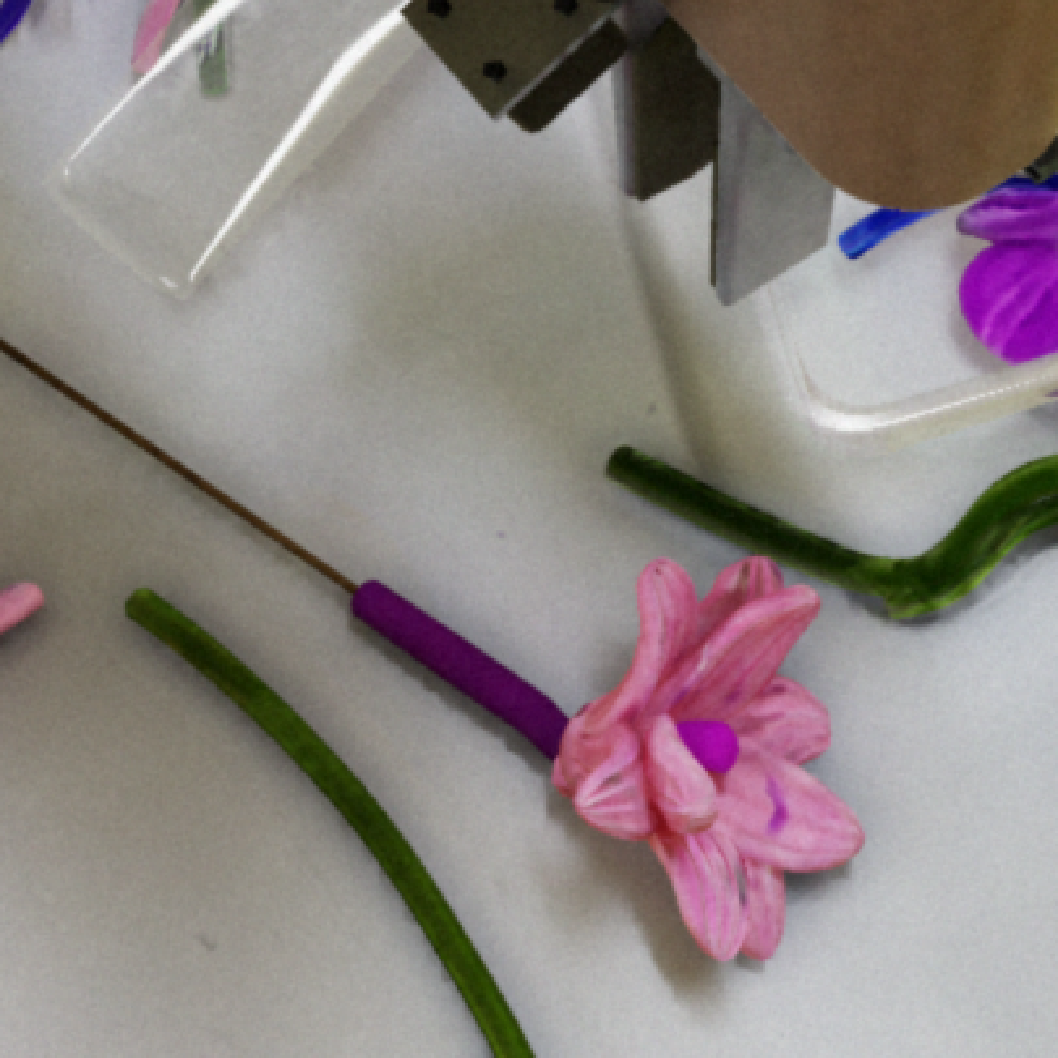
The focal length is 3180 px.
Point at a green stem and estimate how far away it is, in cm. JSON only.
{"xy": [351, 795], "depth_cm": 67.7}
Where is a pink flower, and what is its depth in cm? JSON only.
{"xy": [659, 779], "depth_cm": 62.6}
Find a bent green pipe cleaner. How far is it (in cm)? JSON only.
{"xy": [688, 497], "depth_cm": 69.9}
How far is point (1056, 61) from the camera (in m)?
0.496
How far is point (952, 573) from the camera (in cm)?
68.9
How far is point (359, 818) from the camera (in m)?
0.675
